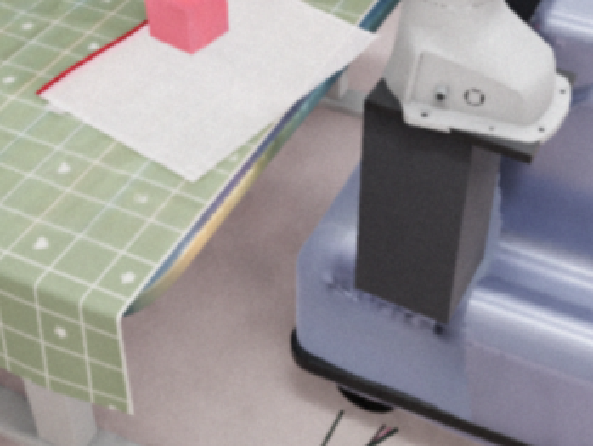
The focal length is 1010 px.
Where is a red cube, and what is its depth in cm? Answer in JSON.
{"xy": [191, 19], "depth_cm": 120.7}
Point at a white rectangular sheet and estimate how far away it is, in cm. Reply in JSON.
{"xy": [133, 85], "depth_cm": 118.8}
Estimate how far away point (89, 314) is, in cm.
94.6
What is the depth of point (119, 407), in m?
1.020
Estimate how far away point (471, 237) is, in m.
1.329
